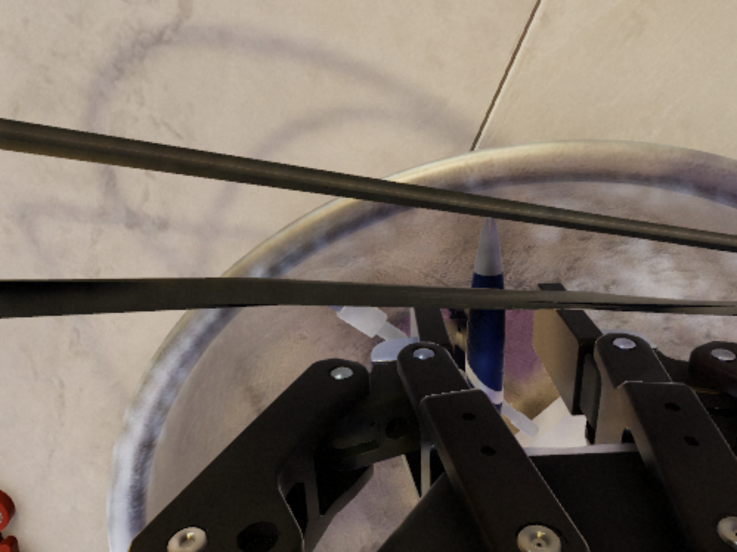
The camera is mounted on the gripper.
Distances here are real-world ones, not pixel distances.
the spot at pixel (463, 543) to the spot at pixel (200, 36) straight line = 15 centimeters
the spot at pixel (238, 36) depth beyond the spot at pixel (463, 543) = 8 centimeters
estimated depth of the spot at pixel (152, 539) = 8 centimeters
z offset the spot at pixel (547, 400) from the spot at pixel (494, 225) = 5 centimeters
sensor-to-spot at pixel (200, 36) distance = 16 centimeters
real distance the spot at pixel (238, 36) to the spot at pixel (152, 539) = 13 centimeters
